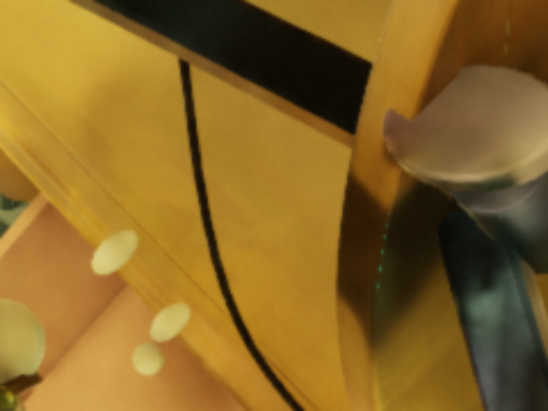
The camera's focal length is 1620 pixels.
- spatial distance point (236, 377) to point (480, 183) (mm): 351
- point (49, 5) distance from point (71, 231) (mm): 134
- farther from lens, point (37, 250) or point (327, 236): point (37, 250)
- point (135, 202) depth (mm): 801
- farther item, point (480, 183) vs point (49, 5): point (49, 5)
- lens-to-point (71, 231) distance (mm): 923
